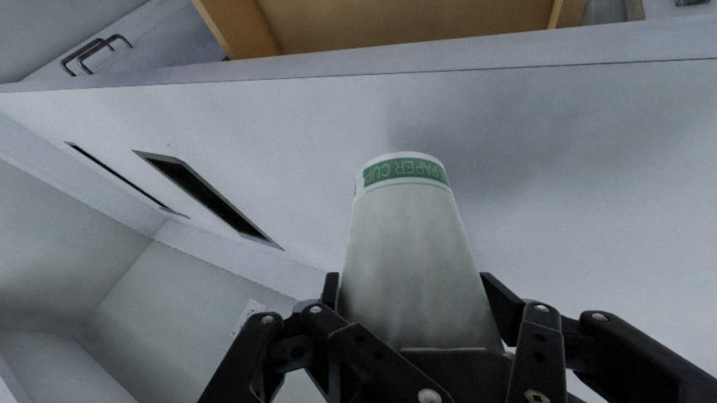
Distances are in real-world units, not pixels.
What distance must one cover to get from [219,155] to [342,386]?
38.0cm

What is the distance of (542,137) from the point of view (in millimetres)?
170

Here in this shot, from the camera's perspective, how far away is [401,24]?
11.76 inches

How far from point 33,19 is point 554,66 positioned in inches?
49.84

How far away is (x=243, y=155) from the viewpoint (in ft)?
1.162

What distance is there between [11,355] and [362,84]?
111.6 centimetres

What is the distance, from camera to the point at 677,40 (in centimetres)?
12.3

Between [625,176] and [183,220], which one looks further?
[183,220]

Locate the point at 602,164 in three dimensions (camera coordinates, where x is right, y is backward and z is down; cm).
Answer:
(15.4, -16.8, -2.3)

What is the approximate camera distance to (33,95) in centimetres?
49.3

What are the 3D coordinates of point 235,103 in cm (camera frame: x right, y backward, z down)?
(-12.4, -26.7, -9.8)

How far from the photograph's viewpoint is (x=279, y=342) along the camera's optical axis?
0.097 metres

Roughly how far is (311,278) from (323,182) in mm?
515

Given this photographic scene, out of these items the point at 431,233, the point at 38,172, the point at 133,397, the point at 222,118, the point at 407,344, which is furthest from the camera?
the point at 38,172

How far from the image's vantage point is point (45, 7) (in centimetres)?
76.3

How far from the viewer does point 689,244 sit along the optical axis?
0.632ft

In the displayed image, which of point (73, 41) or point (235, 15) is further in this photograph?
point (73, 41)

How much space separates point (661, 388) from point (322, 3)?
39.4cm

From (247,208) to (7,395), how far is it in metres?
0.536

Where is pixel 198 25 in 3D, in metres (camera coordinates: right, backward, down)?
(-0.316, -0.525, -0.347)

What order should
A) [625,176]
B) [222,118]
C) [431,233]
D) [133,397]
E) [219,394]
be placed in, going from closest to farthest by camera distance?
[219,394], [431,233], [625,176], [222,118], [133,397]

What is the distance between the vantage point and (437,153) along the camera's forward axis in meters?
0.216

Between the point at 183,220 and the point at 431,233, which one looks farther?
the point at 183,220
